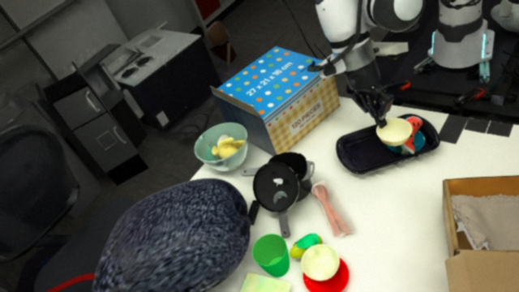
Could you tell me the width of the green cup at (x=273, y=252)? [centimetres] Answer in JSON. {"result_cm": 9.3}
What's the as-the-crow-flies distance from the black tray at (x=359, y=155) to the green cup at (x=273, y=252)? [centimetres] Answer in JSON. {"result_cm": 36.1}
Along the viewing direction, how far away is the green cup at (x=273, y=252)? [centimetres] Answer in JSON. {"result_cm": 90.0}
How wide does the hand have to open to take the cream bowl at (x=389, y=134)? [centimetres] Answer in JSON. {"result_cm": 8.2}
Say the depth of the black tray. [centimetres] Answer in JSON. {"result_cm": 105.7}
